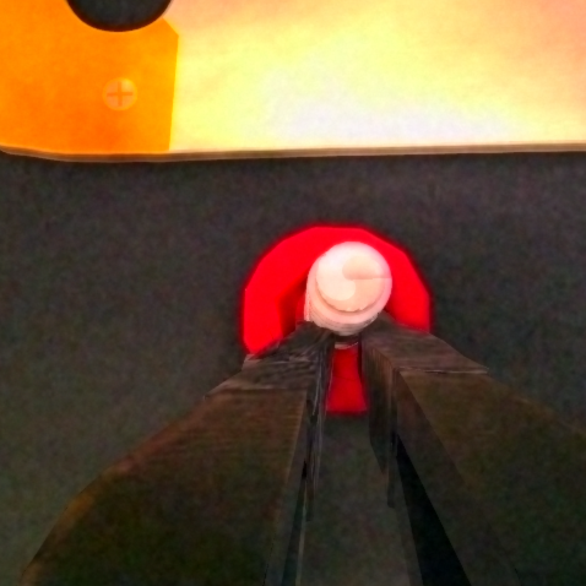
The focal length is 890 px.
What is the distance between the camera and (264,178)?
6.95 inches

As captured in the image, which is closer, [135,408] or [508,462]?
[508,462]

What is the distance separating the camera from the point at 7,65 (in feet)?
0.569

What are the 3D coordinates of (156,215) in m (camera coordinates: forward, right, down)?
(0.175, -0.027, -0.015)

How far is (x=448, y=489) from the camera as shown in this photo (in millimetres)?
92

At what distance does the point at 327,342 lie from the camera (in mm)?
135

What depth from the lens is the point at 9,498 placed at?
0.166 meters

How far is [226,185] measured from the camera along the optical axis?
0.578 ft

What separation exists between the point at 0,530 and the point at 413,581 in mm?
85

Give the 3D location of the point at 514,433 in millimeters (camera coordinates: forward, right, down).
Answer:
(95, 23, 15)

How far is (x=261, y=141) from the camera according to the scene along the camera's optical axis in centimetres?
17.1

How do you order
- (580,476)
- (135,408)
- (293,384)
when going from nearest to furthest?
1. (580,476)
2. (293,384)
3. (135,408)

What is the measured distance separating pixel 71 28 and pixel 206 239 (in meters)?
0.049

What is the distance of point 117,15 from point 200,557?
0.136 metres

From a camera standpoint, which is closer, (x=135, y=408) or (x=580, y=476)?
(x=580, y=476)

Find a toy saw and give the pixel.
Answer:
[565, 33]

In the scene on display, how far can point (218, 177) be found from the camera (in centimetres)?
17.7

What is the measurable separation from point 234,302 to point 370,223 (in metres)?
0.031
